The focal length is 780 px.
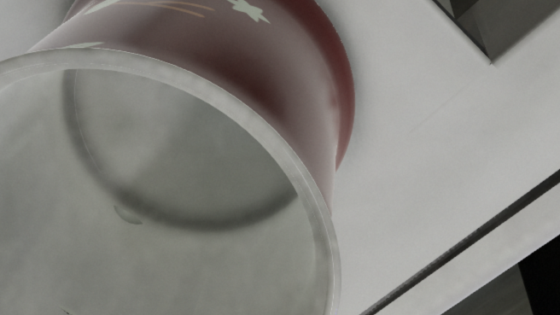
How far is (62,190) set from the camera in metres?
0.223

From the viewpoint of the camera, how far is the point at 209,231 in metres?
0.246

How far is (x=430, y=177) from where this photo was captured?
9.54 inches

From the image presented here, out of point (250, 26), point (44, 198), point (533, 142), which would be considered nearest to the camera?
point (250, 26)

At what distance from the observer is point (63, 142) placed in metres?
0.231

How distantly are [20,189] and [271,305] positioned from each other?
0.073m

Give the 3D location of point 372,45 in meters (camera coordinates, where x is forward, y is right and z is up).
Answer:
(0.227, 0.026, 0.032)

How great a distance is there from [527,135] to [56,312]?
0.464 feet

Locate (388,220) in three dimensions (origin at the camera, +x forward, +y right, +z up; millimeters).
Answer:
(250, 34, -20)

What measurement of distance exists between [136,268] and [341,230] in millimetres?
69

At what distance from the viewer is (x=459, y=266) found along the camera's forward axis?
0.837 ft

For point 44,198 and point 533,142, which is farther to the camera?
point 533,142

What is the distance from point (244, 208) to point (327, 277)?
9.6cm

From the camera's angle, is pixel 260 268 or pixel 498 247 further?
pixel 498 247

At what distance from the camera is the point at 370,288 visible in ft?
0.860

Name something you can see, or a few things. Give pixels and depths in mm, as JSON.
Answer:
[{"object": "red cup", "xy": [96, 164], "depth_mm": 243}]

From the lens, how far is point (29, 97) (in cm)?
20.1

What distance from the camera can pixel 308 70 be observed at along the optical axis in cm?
19.2
